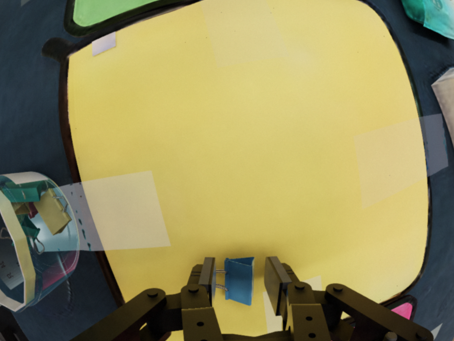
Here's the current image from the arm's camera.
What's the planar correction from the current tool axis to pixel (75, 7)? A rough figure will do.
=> Left: 15 cm; up: 22 cm
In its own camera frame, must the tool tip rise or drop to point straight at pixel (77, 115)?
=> Up
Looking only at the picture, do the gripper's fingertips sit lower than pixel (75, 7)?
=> Yes
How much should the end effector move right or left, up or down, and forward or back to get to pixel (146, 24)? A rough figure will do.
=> Left: 7 cm; up: 18 cm; forward: 1 cm
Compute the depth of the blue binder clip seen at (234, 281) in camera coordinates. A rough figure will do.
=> Around 14 cm
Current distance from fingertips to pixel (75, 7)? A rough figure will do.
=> Around 27 cm
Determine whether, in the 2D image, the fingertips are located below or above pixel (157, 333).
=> Above
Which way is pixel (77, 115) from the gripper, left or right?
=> Left
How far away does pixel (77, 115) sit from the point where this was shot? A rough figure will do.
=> Around 13 cm
